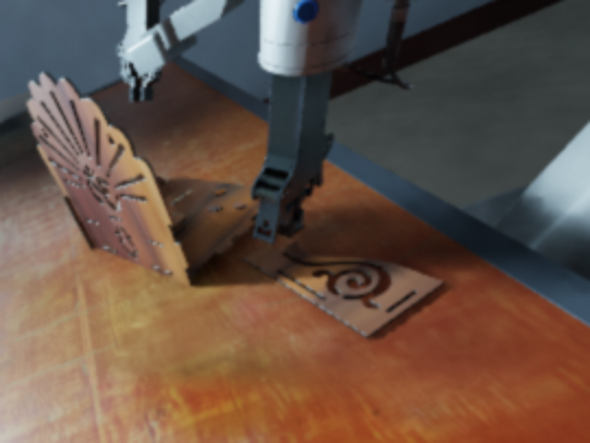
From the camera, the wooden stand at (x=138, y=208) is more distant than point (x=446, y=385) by 0.063 m.
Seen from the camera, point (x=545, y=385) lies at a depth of 0.325 m.
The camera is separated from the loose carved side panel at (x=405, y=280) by 0.408 m.
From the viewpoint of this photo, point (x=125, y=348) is 0.360 m away.
